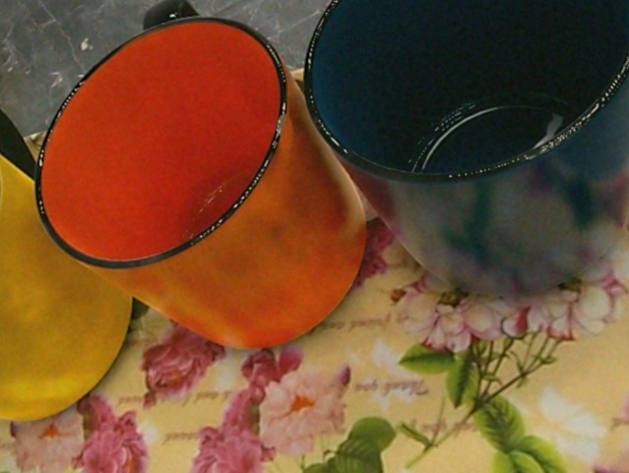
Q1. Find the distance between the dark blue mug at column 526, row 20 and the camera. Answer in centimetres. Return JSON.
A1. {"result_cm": 24.4}

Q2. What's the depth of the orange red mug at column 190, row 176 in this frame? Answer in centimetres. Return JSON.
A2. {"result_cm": 30.1}

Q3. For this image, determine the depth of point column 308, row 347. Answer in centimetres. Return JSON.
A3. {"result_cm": 27.1}

